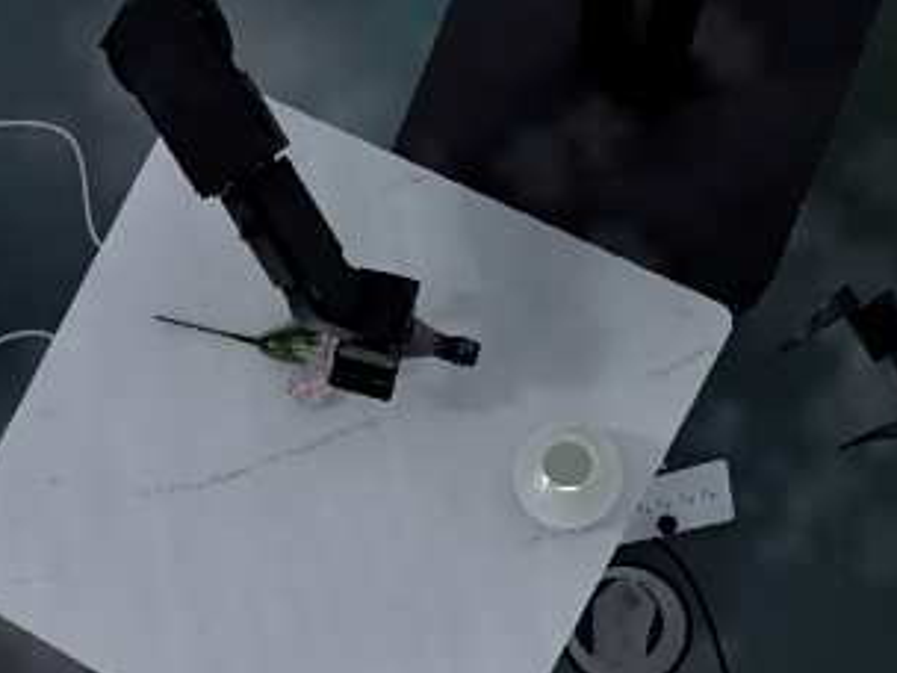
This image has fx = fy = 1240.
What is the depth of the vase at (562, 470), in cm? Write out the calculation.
Actual span ≈ 10.8 cm
Edge pixels: (531, 439), (604, 513)
Apparent span = √((604 − 531)² + (513 − 439)²) = 104 px
Distance from the camera = focal length × actual span / apparent span = 1240 × 10.8 / 104 = 128.8 cm
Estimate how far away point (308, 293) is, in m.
1.112
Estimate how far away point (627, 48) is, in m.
1.871
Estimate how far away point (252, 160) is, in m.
1.055
